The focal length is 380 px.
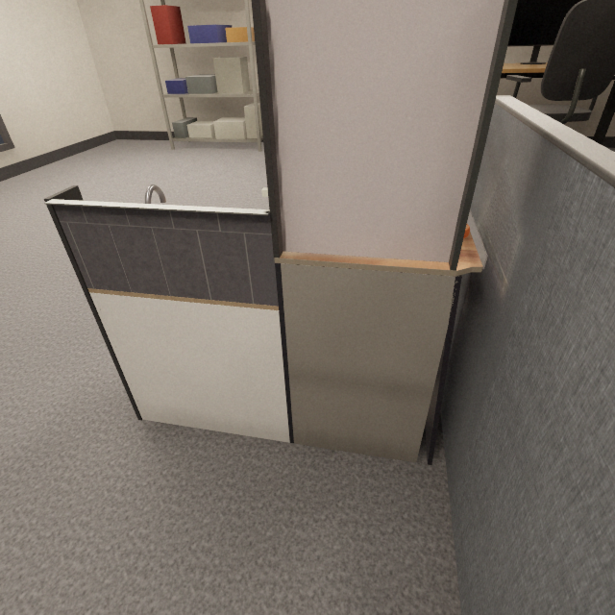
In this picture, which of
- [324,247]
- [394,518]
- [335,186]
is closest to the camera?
[335,186]

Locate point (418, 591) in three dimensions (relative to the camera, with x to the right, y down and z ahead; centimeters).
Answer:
(23.3, 59.6, 80.5)

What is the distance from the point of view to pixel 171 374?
103.9 centimetres

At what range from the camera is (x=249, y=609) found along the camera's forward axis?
787mm

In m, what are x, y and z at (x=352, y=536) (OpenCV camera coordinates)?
(0.105, 0.536, 0.897)

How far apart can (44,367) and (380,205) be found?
1359 millimetres

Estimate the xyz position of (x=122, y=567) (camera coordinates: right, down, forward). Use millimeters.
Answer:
(-413, 581, 856)

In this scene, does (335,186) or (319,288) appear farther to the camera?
(319,288)

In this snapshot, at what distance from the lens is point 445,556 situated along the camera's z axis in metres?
0.857

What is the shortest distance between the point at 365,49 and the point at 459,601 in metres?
1.036

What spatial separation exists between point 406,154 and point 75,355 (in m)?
1.393

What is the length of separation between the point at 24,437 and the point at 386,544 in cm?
107.5

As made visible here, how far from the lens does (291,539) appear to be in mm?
895

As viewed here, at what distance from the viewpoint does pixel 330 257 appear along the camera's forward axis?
76.2 cm

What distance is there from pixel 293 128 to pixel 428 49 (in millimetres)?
230

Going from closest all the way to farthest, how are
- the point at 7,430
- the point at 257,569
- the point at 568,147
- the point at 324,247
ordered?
the point at 568,147
the point at 324,247
the point at 257,569
the point at 7,430

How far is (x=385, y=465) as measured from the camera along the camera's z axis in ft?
3.423

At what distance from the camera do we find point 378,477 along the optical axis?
1.017 m

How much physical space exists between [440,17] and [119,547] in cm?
119.7

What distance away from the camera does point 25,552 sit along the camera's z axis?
0.888 meters

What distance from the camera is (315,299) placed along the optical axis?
0.804 metres

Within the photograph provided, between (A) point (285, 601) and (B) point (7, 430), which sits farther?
(B) point (7, 430)

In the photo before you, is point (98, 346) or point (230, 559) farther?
point (98, 346)
